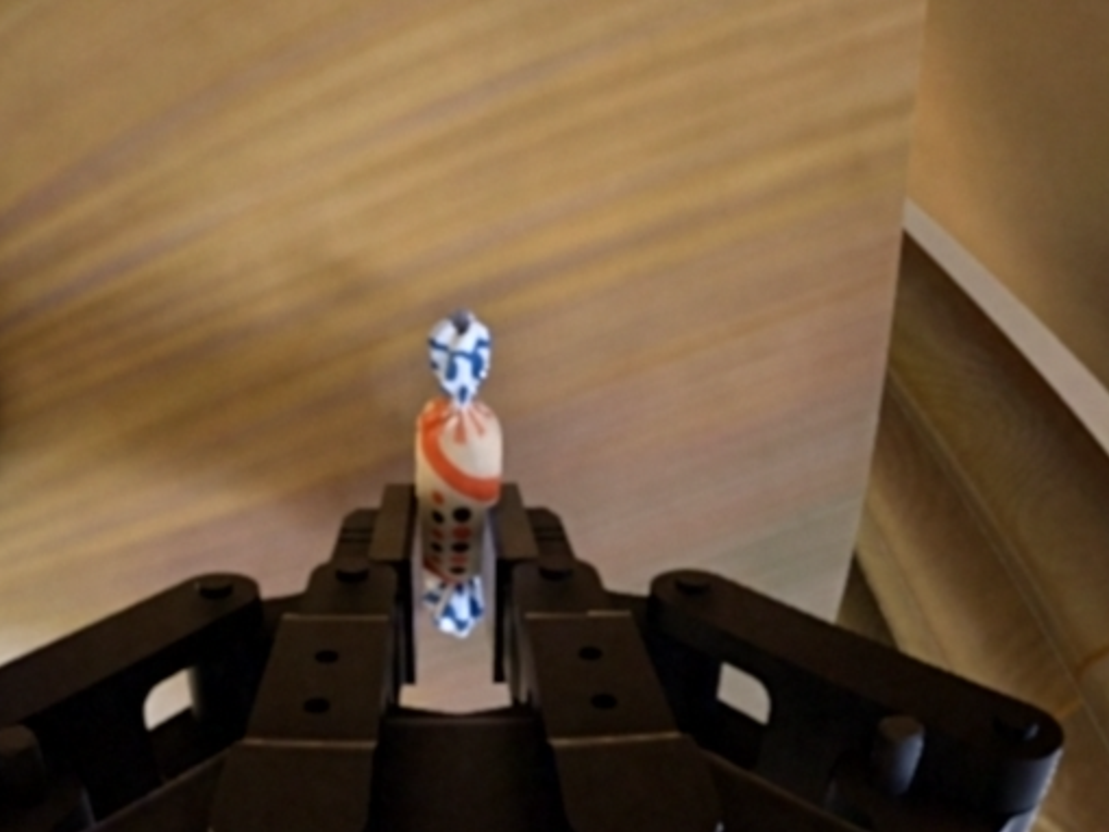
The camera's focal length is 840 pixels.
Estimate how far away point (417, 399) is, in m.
0.172
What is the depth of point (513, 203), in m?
0.148
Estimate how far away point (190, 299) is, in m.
0.154
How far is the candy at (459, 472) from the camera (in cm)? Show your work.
Real size ≈ 1.4 cm
Edge pixels: (416, 472), (501, 472)
Size in the image = 501 - 416 = 85 px
Distance = focal length · real size / size in the image = 840 · 1.4 / 85 = 13.8 cm
